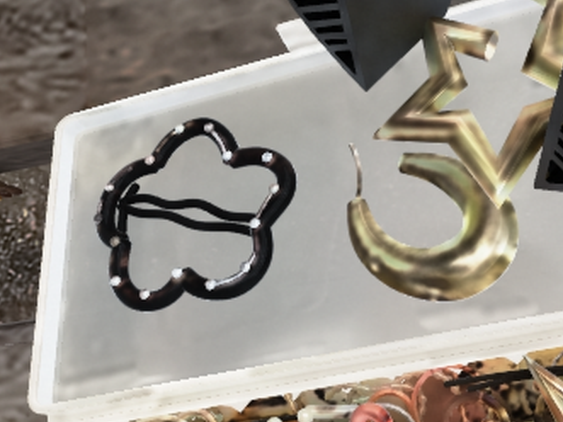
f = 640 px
### Work out which of the black flower clip located at <104, 218> and the gold star earring located at <446, 70> is closer to the camera. Answer in a sentence.
From the camera's viewpoint, the closer of the black flower clip located at <104, 218> and the gold star earring located at <446, 70> is the gold star earring.

### Based on this photo, what's the distance between the gold crescent hoop earring located at <451, 273> and the gold star earring located at <446, 70>, in millimetres? Answer in a sentence.
As the crow flies, the gold crescent hoop earring located at <451, 273> to the gold star earring located at <446, 70> is 35 mm.

### Please determine whether point <9, 349> is closer to the camera than the gold crescent hoop earring located at <451, 273>. (Y/N)
N.

### Note to self: check how much farther point <19, 11> is from the camera than point <460, 150>. Use millimetres. Answer in a sentence.
The extra depth of point <19, 11> over point <460, 150> is 87 mm.

### From the camera, how far is point <11, 97>, in millimetres? Answer in a sentence.
The camera is separated from point <11, 97> by 183 mm.

### Which object lies further away from the lens, point <424, 291> or point <150, 31>? Answer in a sentence.
Between point <424, 291> and point <150, 31>, the one lying at greater depth is point <150, 31>.

### Give the depth of point <380, 249> relative to the camera. Use millimetres. Answer in a sentence.
From where the picture was taken, point <380, 249> is about 119 mm away.

